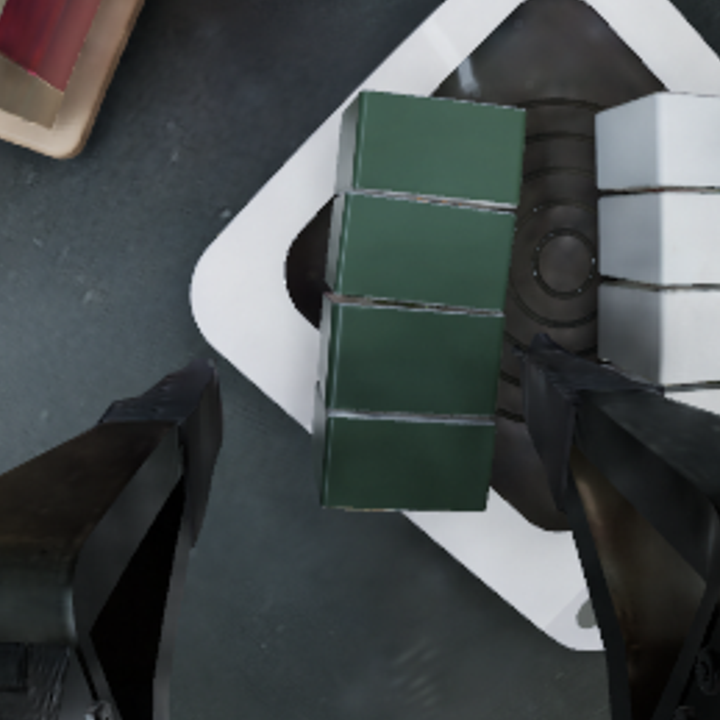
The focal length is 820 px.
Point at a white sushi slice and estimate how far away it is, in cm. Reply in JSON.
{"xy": [676, 340], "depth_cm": 17.4}
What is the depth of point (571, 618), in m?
0.23
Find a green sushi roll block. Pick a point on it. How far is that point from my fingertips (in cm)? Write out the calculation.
Where the fingertips would meet: pixel (365, 373), depth ~ 15.6 cm
Green sushi roll block: pixel (410, 457), depth ~ 17.1 cm
Ahead = object depth - fingertip depth = 17.1 - 15.6 = 1.5 cm
Right of the fingertips ~ 1.0 cm
Down from the fingertips ~ 1.8 cm
Distance = sqrt(ahead**2 + right**2 + down**2) = sqrt(1.5**2 + 1.0**2 + 1.8**2) = 2.5 cm
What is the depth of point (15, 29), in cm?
15.2
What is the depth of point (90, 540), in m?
0.08
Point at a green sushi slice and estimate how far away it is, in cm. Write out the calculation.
Pixel: (415, 257)
Opposite edges: (328, 241), (510, 262)
Size in pixels = sqrt((510 - 328)**2 + (262 - 241)**2) = 183 px
Real size ~ 4.0 cm
Depth = focal length * real size / size in pixels = 820 * 4.0 / 183 = 17.9 cm
